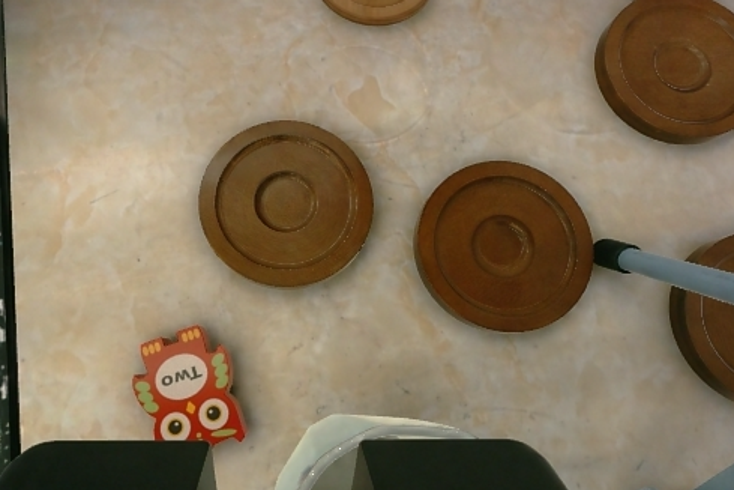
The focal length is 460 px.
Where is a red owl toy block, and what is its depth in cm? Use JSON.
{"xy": [180, 376], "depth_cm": 26.4}
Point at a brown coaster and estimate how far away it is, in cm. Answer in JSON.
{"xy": [260, 229], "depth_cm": 29.1}
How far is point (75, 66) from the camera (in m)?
0.321
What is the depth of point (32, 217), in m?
0.300
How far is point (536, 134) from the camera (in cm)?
31.6
